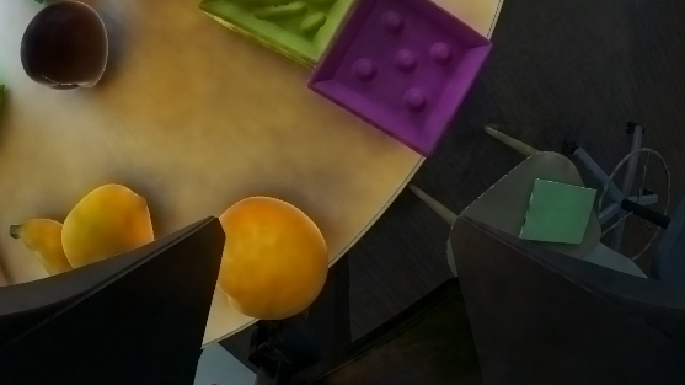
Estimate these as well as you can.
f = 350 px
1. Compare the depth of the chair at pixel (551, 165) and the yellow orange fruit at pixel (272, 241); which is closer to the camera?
yellow orange fruit
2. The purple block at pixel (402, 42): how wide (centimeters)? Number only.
5.5
